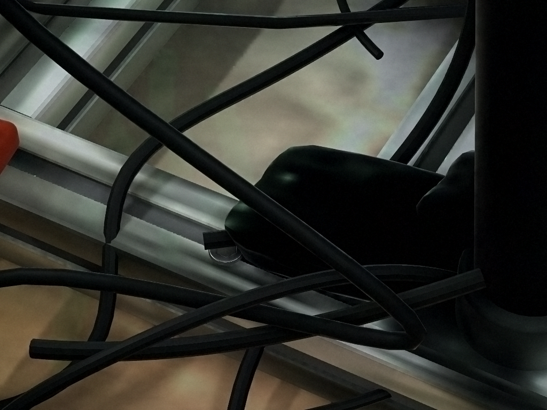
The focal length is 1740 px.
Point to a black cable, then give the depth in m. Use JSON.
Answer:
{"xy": [303, 231], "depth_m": 0.490}

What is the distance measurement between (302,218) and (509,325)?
8.0cm

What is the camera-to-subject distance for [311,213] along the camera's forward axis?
1.840ft

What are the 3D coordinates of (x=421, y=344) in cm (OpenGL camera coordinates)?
(4.6, -4.4, -54.4)

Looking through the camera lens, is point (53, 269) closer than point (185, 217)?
Yes

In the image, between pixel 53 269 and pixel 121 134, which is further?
pixel 121 134

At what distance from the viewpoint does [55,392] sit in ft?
1.704

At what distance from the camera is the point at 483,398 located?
537 millimetres

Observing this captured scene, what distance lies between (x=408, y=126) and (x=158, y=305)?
0.107 meters

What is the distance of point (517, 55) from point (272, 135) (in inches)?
9.12

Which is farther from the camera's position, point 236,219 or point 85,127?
point 85,127

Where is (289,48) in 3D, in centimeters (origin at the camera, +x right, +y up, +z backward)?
(0.6, 6.2, -69.1)

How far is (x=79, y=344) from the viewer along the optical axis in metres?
0.542

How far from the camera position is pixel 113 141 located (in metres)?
0.663

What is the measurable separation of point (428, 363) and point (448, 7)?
149 mm

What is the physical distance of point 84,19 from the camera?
655 mm

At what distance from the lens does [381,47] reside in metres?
0.690

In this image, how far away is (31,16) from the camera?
0.468 meters
